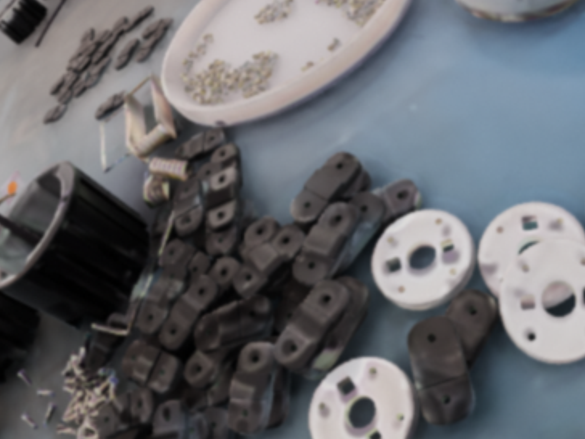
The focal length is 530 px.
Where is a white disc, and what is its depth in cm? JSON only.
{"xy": [325, 420], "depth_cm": 11.5}
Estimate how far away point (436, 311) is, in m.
0.115
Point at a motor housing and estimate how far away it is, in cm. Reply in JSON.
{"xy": [20, 16], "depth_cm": 45.8}
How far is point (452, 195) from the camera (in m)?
0.125
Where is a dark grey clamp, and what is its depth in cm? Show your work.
Position in the image: (322, 193)
Edge pixels: (295, 219), (353, 156)
Size in pixels = sqrt((353 - 295)**2 + (219 - 156)**2) = 86 px
Physical size ~ 2.4 cm
Depth = focal length * physical size / size in pixels = 530 * 2.4 / 86 = 14.8 cm
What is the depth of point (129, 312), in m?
0.171
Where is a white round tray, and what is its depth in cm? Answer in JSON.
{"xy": [323, 23], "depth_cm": 18.5}
